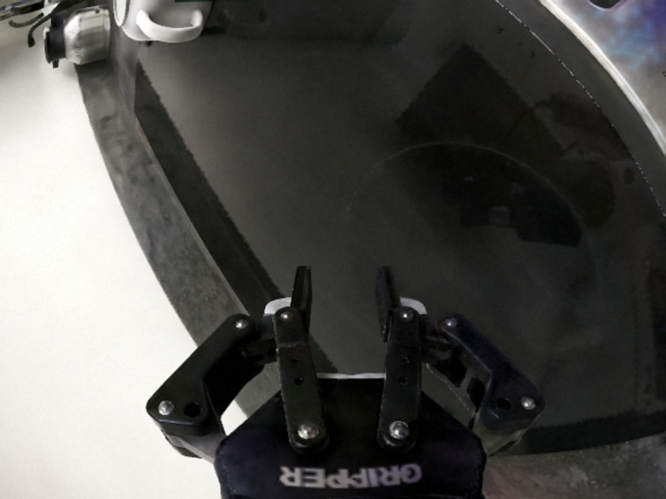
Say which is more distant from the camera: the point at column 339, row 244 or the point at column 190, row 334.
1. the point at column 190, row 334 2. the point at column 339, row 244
1. the point at column 190, row 334
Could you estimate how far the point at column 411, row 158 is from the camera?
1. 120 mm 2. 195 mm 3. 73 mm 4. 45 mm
2. 195 mm
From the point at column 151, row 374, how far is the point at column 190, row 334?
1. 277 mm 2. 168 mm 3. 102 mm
3. 102 mm
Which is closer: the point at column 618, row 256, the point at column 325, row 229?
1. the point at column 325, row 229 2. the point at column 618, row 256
2. the point at column 618, row 256
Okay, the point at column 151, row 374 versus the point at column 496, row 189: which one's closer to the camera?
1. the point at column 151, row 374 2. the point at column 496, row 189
2. the point at column 496, row 189
